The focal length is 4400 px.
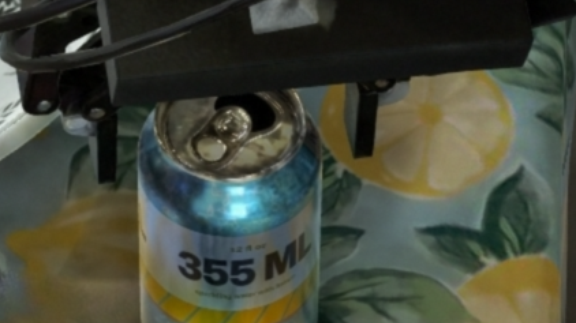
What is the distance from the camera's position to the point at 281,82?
1394 millimetres

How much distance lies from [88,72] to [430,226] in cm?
21.3

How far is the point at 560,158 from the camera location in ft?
5.631

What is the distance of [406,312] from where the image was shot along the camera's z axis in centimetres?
165.6

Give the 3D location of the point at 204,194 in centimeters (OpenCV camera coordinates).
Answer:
(-2.9, 1.2, 154.8)

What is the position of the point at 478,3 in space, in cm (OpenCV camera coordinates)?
(6.0, -5.0, 139.3)

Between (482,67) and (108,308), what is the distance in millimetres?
297

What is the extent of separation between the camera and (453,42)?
4.553 ft

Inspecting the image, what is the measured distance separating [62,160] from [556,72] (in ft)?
0.662

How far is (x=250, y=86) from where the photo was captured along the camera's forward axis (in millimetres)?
1393

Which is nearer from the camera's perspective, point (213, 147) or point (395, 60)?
point (395, 60)

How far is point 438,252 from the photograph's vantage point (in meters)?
1.679

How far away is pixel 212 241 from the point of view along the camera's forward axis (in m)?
1.560

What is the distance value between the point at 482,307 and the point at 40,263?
168 mm

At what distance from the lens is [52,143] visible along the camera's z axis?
1697 mm
